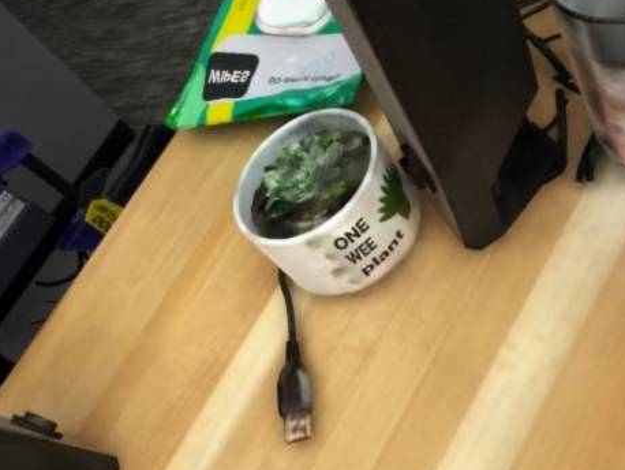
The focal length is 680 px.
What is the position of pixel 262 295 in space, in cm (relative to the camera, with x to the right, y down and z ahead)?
(-2.8, 3.4, 37.8)

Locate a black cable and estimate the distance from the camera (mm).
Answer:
[288,384], 325 mm

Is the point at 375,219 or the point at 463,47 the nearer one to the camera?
the point at 463,47

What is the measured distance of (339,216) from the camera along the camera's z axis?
0.302 meters

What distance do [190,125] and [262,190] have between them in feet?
0.444

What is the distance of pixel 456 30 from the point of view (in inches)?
9.56

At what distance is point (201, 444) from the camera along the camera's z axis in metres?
0.344

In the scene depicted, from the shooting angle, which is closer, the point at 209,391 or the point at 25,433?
the point at 25,433

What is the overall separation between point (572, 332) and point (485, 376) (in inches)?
1.55

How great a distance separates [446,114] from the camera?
25.9 cm

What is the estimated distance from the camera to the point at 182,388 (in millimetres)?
371

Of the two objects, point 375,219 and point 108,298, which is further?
point 108,298

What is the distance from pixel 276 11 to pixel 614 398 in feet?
1.062

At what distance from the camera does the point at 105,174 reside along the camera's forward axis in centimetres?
72.7

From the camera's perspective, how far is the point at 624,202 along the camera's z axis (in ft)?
0.988

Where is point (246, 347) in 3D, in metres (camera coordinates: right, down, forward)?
(-0.036, 0.061, 0.364)

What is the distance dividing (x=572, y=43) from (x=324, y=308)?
169 millimetres

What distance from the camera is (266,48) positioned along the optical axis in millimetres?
462
